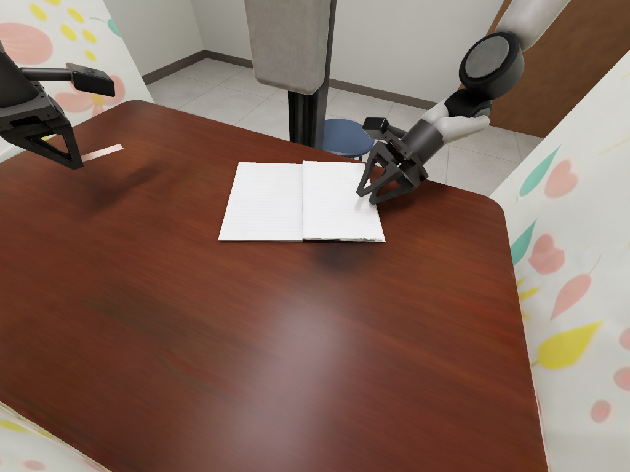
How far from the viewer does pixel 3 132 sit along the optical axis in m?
0.272

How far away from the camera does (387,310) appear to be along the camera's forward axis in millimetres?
330

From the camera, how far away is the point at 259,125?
196.9 centimetres

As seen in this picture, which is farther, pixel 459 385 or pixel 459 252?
pixel 459 252

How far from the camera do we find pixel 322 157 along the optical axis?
21.18 inches

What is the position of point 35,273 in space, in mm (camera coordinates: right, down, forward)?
(-415, 55, 332)

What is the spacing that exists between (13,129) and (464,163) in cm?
226.6

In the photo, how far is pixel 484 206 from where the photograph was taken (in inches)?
18.54

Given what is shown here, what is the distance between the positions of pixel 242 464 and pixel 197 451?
0.162 ft

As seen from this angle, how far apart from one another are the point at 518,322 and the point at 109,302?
0.592 meters

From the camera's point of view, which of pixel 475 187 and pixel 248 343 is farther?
pixel 475 187

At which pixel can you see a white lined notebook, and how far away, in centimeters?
(300, 214), 42.1 centimeters

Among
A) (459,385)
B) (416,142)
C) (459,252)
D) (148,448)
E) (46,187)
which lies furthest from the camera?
(46,187)

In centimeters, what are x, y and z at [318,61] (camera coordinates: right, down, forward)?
(0.8, -39.4, 50.4)

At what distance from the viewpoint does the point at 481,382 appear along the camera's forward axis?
0.931ft

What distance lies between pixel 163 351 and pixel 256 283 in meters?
0.139

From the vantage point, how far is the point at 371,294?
34.3 centimetres

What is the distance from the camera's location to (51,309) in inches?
11.96
